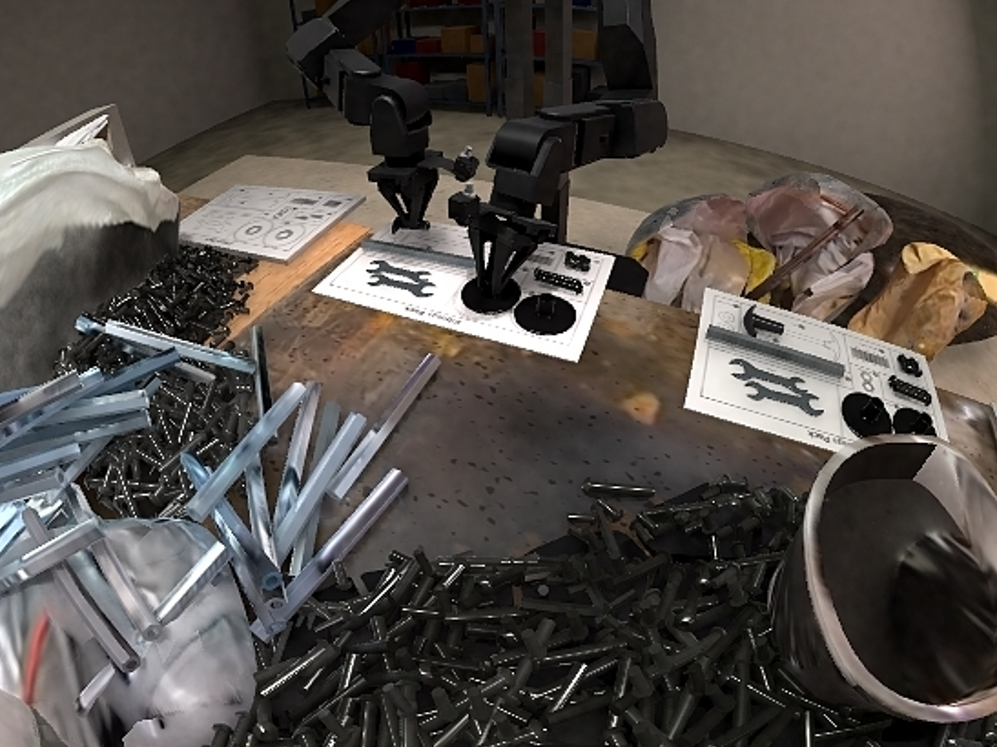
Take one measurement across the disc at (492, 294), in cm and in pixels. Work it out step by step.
Real size ≈ 7.4 cm
Edge pixels: (461, 294), (520, 294)
Apparent size = 520 - 461 = 59 px
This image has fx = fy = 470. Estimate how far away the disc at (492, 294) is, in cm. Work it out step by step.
Depth = focal length × real size / apparent size = 470 × 7.4 / 59 = 58.9 cm
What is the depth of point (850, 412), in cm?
40.0
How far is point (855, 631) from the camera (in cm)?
15.5
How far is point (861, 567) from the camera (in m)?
0.185
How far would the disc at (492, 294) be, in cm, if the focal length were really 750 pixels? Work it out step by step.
Depth = focal length × real size / apparent size = 750 × 7.4 / 59 = 94.1 cm
